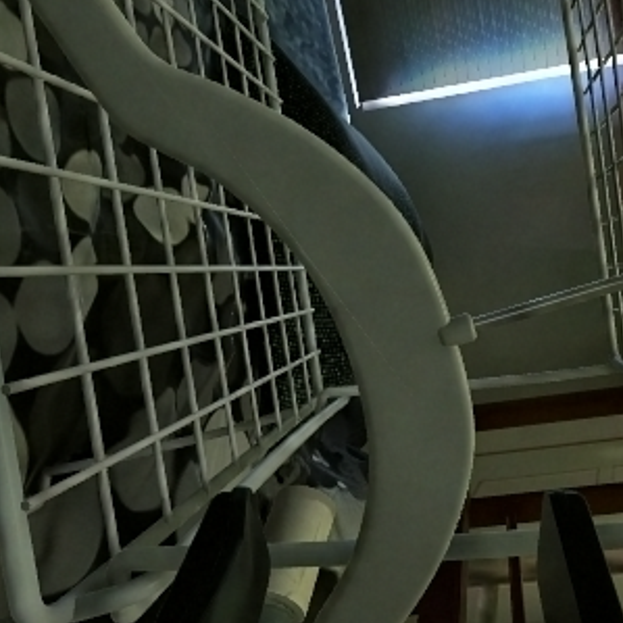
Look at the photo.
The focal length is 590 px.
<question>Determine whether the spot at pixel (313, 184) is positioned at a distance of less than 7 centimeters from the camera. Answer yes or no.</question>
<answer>No</answer>
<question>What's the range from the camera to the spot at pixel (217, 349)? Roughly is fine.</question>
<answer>26 centimeters</answer>
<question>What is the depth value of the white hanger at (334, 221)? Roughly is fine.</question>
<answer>11 centimeters</answer>
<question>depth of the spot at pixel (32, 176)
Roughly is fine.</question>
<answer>41 centimeters</answer>
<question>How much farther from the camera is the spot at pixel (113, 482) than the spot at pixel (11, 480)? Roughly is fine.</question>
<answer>28 centimeters</answer>
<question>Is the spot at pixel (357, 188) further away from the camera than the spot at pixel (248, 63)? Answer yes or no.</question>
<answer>No</answer>
